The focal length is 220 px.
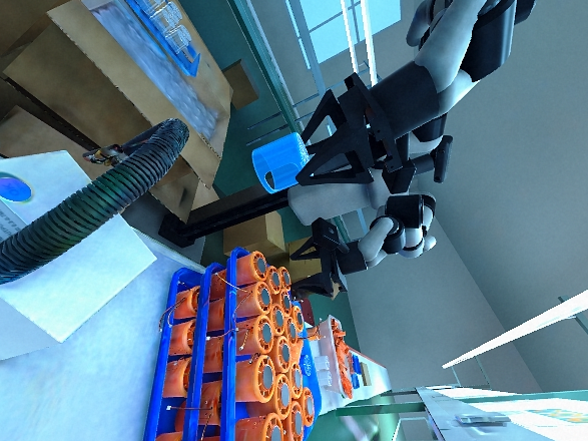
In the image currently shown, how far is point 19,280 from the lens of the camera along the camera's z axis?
180 millimetres

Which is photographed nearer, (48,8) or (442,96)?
(442,96)

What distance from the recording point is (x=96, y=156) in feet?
1.127

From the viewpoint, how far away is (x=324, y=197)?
2.538ft

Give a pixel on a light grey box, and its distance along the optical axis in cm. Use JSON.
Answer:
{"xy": [24, 229], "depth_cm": 15.4}

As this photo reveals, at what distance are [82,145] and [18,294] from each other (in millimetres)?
830

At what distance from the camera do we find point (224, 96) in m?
1.090

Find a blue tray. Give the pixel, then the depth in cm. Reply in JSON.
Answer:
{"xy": [156, 23], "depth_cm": 75.8}

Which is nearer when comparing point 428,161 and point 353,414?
point 428,161

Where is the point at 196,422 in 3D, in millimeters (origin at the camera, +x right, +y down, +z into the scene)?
(-131, 273, 287)

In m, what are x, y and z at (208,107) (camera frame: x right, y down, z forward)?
(-0.410, -0.545, 1.065)

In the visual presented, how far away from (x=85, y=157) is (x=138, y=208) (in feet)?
2.521

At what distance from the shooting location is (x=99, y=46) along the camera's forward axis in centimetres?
51.1

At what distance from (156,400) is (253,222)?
5.060 ft

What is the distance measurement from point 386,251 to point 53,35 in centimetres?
96.2

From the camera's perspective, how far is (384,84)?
19.9cm

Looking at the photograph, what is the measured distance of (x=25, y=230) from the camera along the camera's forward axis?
0.504ft

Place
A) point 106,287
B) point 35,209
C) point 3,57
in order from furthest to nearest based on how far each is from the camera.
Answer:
point 3,57 → point 106,287 → point 35,209

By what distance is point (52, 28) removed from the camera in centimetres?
56.1
